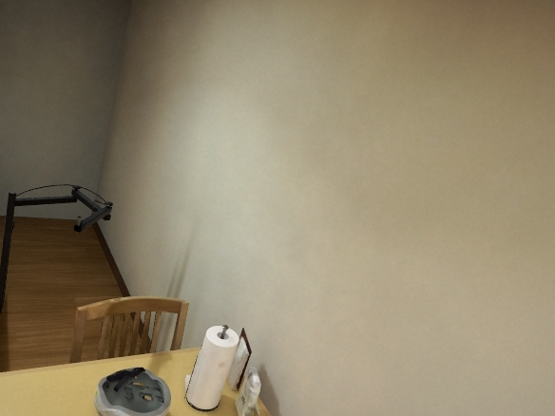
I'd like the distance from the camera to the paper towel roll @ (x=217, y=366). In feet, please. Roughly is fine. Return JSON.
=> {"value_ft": 5}
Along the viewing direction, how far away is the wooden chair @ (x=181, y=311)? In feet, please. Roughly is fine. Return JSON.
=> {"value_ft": 7}
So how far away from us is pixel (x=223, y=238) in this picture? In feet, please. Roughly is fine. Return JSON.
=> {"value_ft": 7}
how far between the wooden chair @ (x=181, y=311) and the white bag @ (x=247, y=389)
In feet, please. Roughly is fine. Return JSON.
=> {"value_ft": 2}
